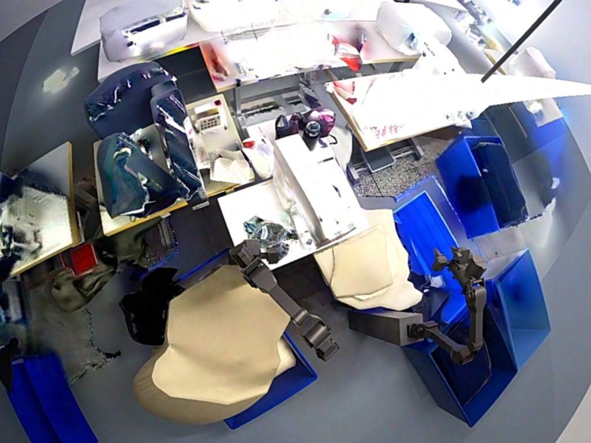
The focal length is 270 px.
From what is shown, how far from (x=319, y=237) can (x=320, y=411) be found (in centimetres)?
159.6

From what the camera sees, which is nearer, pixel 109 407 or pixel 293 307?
pixel 293 307

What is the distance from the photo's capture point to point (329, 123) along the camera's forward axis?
1.201 m

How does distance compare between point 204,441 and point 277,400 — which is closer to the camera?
point 277,400

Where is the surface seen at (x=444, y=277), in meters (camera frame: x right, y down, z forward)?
(1.213, 0.458, 1.891)

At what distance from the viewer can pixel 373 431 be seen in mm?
1612

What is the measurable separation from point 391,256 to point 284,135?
90.4 centimetres

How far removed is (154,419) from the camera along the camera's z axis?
1.412 meters

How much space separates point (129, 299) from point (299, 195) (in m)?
1.146

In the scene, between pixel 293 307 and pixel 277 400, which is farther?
pixel 277 400

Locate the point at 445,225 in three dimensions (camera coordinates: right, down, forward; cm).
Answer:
(104.7, 2.6, 164.6)

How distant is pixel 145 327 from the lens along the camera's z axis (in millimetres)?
1182

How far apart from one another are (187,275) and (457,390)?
2.063 metres

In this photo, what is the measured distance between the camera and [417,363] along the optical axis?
1.673 metres

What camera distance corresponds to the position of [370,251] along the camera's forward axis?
137.5 cm

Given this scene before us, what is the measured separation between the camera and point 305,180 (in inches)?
31.92

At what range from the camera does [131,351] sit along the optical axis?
5.033 ft
